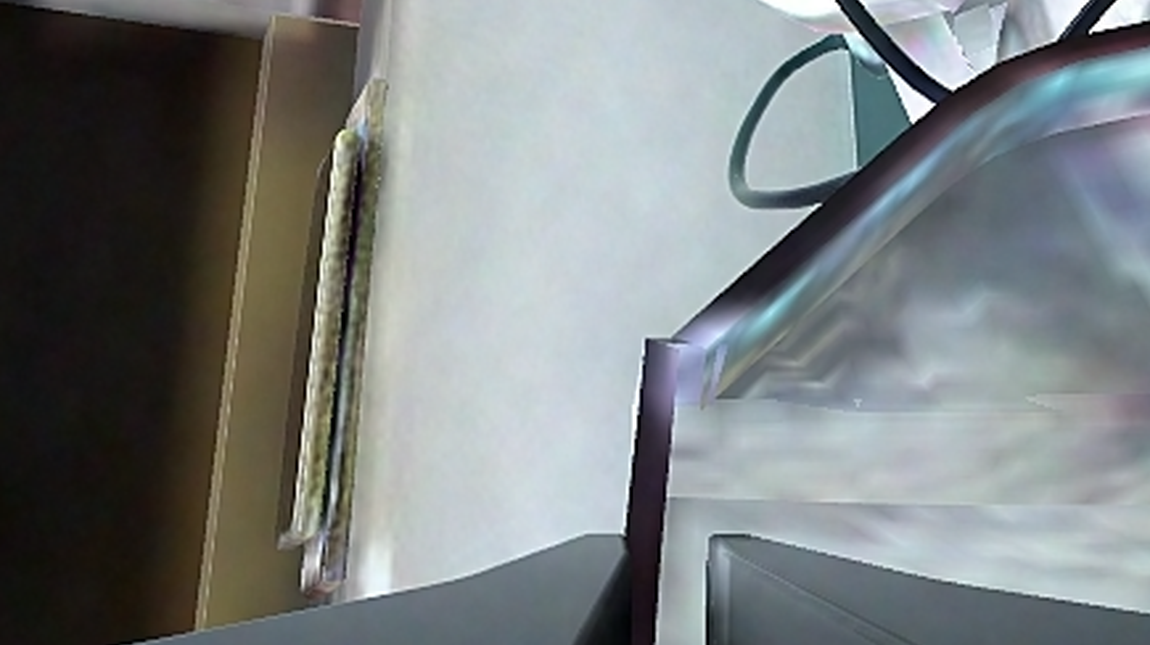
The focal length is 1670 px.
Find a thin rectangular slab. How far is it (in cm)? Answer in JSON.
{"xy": [313, 421], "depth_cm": 55.7}
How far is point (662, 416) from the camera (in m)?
0.100
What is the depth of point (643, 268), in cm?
61.7
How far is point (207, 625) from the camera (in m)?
0.609
